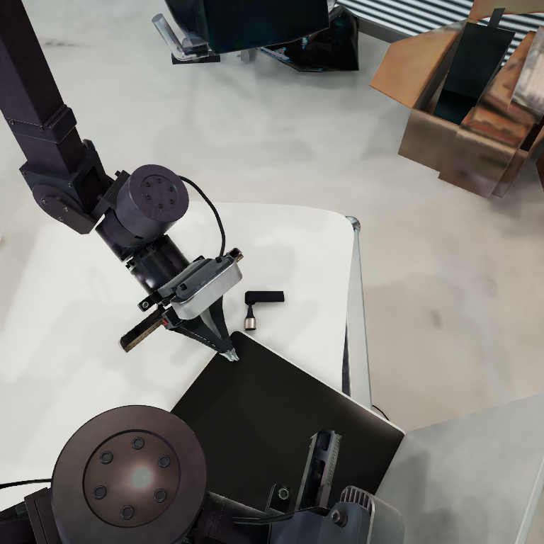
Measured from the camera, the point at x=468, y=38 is 1.69 meters away.
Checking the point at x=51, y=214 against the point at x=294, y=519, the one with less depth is the point at x=294, y=519.
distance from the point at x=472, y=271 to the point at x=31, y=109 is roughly 1.36 meters
